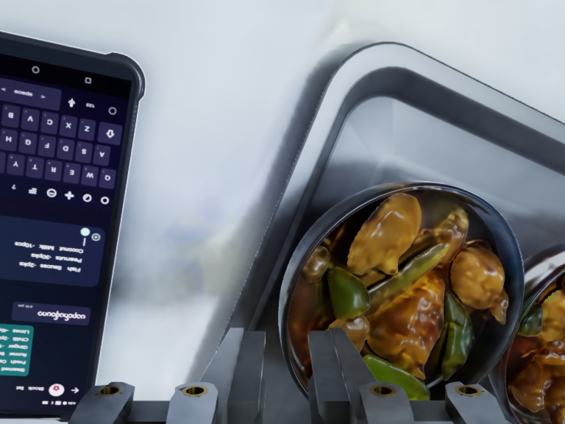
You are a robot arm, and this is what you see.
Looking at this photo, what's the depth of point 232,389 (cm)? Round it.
The depth of point 232,389 is 14 cm.
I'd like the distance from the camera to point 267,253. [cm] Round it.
As far as I can tell, point 267,253 is 24 cm from the camera.
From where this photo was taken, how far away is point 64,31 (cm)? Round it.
As far as I can tell, point 64,31 is 21 cm from the camera.
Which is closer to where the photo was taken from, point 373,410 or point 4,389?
Comparing how far point 373,410 and point 4,389 are from the camera, the nearer is point 373,410.
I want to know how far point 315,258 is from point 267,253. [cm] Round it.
distance from point 315,258 to point 267,253 is roughly 4 cm
